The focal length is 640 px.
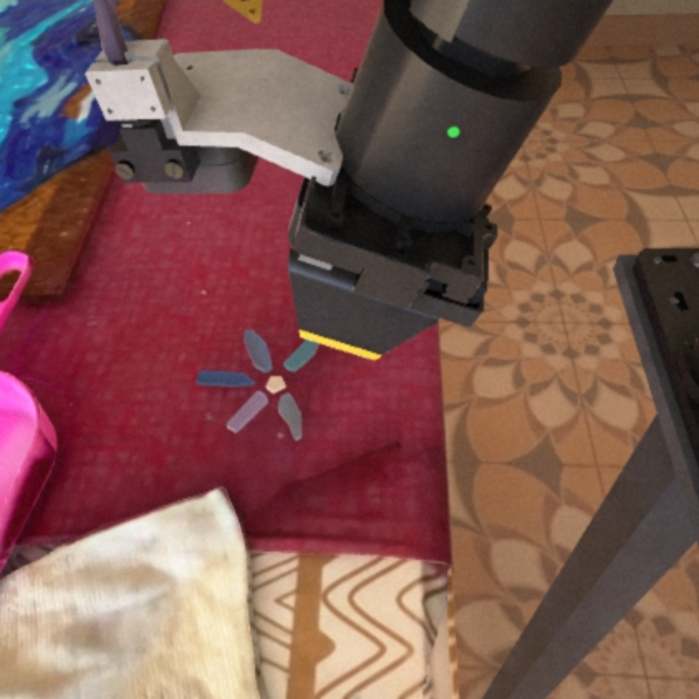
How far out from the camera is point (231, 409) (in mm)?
336

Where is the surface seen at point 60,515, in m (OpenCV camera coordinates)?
(-0.138, 0.079, 0.297)

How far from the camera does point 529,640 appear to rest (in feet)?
2.178

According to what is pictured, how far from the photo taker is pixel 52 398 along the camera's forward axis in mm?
343

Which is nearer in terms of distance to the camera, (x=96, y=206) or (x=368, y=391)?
(x=368, y=391)

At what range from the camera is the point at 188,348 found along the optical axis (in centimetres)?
36.5

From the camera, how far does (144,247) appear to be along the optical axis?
0.424 m

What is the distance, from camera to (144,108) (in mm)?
187

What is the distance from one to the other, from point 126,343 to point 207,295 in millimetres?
57

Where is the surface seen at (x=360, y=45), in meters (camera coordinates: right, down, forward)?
(0.010, -0.285, 0.607)

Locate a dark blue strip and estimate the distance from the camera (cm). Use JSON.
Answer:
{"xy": [204, 376], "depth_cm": 34.5}

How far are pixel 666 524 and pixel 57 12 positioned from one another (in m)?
0.722

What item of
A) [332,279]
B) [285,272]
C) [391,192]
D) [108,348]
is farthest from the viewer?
[285,272]

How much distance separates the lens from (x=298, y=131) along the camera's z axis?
20.4 centimetres

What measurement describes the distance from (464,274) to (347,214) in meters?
0.041

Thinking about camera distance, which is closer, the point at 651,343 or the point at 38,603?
the point at 38,603

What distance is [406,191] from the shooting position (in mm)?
199

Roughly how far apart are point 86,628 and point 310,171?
8.06 inches

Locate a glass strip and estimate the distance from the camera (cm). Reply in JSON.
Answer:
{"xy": [254, 345], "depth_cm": 35.8}
